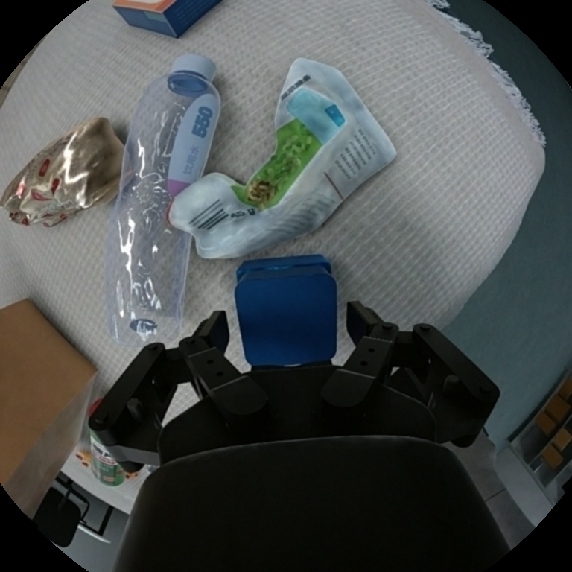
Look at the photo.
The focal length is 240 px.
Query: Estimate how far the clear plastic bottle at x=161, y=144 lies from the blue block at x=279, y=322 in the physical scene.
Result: 0.132 m
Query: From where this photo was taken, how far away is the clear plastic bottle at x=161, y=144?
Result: 0.112 m
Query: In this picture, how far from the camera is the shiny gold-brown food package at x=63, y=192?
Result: 0.120 m
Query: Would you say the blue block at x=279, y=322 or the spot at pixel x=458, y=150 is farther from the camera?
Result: the spot at pixel x=458, y=150
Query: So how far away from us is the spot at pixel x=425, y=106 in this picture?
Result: 0.155 m
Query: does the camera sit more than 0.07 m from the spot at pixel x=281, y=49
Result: yes
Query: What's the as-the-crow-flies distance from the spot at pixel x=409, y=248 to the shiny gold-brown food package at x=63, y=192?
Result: 0.298 m
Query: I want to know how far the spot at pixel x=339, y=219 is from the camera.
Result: 0.186 m
